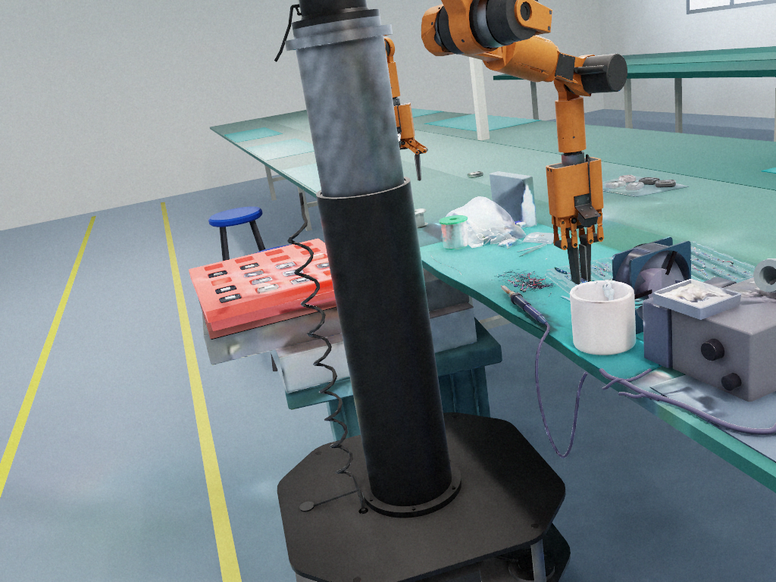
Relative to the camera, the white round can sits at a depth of 96.4 centimetres.
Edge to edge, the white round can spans 8.6 centimetres.
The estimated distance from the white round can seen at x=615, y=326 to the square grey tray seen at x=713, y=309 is 14.7 centimetres.
